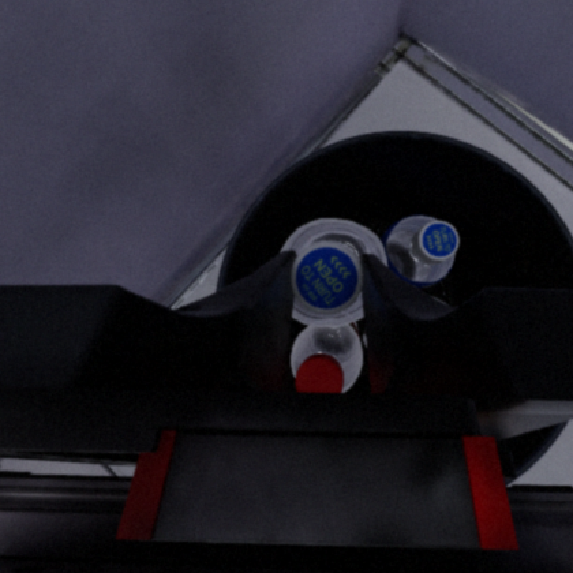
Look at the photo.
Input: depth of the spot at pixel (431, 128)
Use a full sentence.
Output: The spot at pixel (431, 128) appears at a camera distance of 0.430 m.
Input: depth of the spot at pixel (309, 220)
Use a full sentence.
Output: The spot at pixel (309, 220) appears at a camera distance of 0.336 m.
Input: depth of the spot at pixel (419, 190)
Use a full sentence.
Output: The spot at pixel (419, 190) appears at a camera distance of 0.277 m.
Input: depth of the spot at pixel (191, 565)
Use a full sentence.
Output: The spot at pixel (191, 565) appears at a camera distance of 0.032 m.
